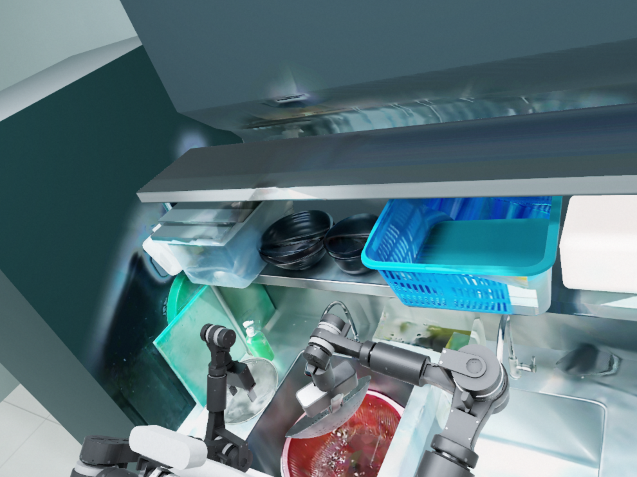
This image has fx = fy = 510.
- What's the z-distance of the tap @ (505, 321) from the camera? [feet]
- 4.2 feet.
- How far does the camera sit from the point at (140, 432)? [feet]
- 3.0 feet.
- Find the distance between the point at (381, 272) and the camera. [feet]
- 3.7 feet.
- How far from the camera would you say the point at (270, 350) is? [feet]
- 6.1 feet.
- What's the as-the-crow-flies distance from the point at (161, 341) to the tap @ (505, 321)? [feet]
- 3.4 feet.
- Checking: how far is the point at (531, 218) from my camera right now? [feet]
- 4.2 feet.
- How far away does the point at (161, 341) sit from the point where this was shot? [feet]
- 5.2 feet.
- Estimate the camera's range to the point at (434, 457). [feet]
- 2.6 feet.
